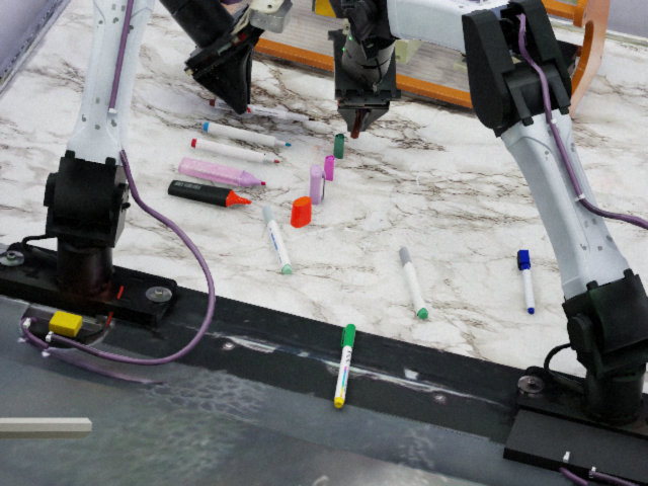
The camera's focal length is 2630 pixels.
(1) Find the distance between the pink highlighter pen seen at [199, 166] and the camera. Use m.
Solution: about 3.17 metres
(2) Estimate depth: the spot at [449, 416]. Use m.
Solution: about 2.85 metres
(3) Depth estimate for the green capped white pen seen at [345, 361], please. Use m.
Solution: about 2.90 metres
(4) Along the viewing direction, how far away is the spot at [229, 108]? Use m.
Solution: about 3.28 metres
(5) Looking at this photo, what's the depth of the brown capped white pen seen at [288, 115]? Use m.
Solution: about 3.26 metres
